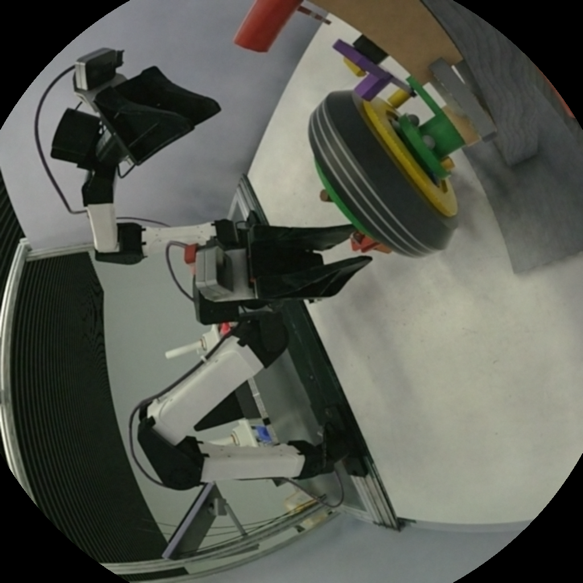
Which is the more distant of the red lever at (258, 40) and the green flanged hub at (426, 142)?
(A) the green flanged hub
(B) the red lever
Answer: (A)
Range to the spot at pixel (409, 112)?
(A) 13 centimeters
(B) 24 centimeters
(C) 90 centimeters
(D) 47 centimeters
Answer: (B)
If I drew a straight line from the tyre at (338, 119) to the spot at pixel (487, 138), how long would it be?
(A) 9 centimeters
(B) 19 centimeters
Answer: (A)
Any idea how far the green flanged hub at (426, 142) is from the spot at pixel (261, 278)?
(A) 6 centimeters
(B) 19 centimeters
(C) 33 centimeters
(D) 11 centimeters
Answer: (B)
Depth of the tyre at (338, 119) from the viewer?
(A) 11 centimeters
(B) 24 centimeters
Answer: (A)
